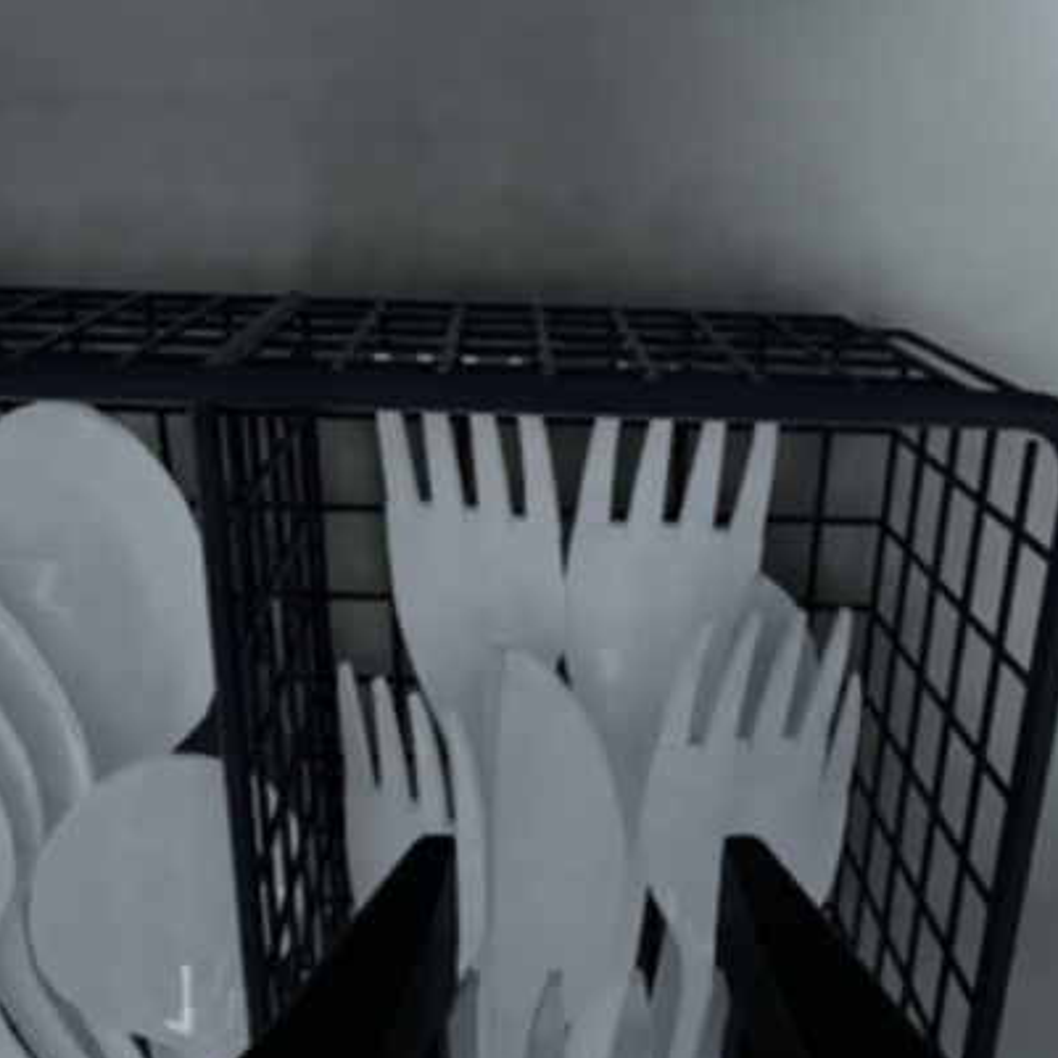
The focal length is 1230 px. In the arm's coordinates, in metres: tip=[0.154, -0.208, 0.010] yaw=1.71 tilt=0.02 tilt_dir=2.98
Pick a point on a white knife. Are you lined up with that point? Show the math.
White knife: at (547, 792)
Spot straight below the gripper: (586, 533)
Gap right in the picture ≈ -0.004 m
Gap up in the picture ≈ -0.038 m
Picture right, in the arm's axes = (cos(yaw), sin(yaw)) = (cos(1.71), sin(1.71)) = (-0.139, 0.990)
Picture up, in the arm's axes = (-sin(yaw), cos(yaw)) = (-0.990, -0.139)
Move = gap right * picture right + gap up * picture up = -0.004 * (-0.139, 0.990) + (-0.038) * (-0.990, -0.139) = (0.038, 0.001) m
Goal = tip + move = (0.154, -0.208) + (0.038, 0.001) = (0.192, -0.207) m
Distance to move = sqrt(0.038^2 + 0.001^2) = 0.038 m
Lined up (within 0.02 m)? 0.038 >= 0.02, so no
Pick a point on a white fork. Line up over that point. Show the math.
White fork: at (777, 798)
Spot straight below the gripper: (586, 533)
Gap right in the picture ≈ 0.029 m
Gap up in the picture ≈ -0.044 m
Picture right, in the arm's axes = (cos(yaw), sin(yaw)) = (cos(1.71), sin(1.71)) = (-0.139, 0.990)
Picture up, in the arm's axes = (-sin(yaw), cos(yaw)) = (-0.990, -0.139)
Move = gap right * picture right + gap up * picture up = 0.029 * (-0.139, 0.990) + (-0.044) * (-0.990, -0.139) = (0.040, 0.035) m
Goal = tip + move = (0.154, -0.208) + (0.040, 0.035) = (0.194, -0.173) m
Distance to move = sqrt(0.040^2 + 0.035^2) = 0.053 m
Already lined up (within 0.02 m)? 0.053 >= 0.02, so no
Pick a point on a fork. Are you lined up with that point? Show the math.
Fork: at (378, 811)
Spot straight below the gripper: (586, 533)
Gap right in the picture ≈ -0.031 m
Gap up in the picture ≈ -0.053 m
Picture right, in the arm's axes = (cos(yaw), sin(yaw)) = (cos(1.71), sin(1.71)) = (-0.139, 0.990)
Picture up, in the arm's axes = (-sin(yaw), cos(yaw)) = (-0.990, -0.139)
Move = gap right * picture right + gap up * picture up = -0.031 * (-0.139, 0.990) + (-0.053) * (-0.990, -0.139) = (0.057, -0.023) m
Goal = tip + move = (0.154, -0.208) + (0.057, -0.023) = (0.211, -0.231) m
Distance to move = sqrt(0.057^2 + (-0.023)^2) = 0.061 m
Lined up (within 0.02 m)? 0.061 >= 0.02, so no
